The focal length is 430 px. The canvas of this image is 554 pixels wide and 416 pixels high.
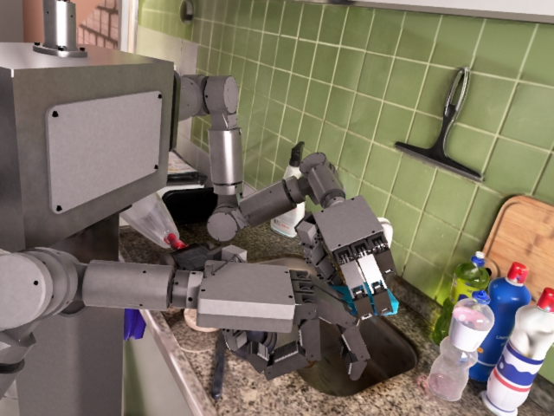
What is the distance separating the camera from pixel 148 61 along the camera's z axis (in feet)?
2.17

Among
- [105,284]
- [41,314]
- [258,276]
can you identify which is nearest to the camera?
[41,314]

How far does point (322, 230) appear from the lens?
731mm

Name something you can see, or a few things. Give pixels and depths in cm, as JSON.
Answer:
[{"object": "clear dish soap bottle", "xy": [459, 354], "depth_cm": 72.7}, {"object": "white cleaner bottle", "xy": [525, 337], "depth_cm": 69.5}, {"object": "black squeegee", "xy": [452, 113], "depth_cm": 90.7}, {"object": "knife", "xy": [219, 365], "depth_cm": 74.3}]

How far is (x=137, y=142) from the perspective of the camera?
26.31 inches

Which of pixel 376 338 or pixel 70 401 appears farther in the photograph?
pixel 376 338

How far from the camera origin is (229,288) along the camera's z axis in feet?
1.53

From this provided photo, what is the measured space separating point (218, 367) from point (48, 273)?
421 mm

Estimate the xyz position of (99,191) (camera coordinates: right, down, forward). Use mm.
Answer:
(-254, -23, 613)

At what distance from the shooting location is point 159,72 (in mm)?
682

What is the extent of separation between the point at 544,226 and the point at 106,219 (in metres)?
0.75

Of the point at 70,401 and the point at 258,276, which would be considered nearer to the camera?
the point at 258,276

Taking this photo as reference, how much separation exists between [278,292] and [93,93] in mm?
350

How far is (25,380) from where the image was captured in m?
0.76

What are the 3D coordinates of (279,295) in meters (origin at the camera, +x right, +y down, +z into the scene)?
(0.002, 0.095, 0.462)

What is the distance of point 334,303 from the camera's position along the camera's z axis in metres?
0.50

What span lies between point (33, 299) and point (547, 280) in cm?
80.1

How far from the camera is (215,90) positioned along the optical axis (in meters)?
0.92
